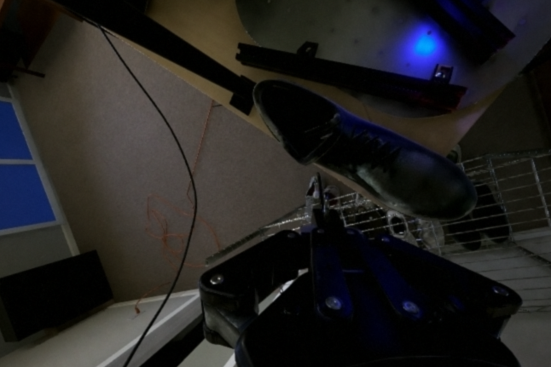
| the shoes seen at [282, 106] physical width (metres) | 0.074 |
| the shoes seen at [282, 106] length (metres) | 0.289 |
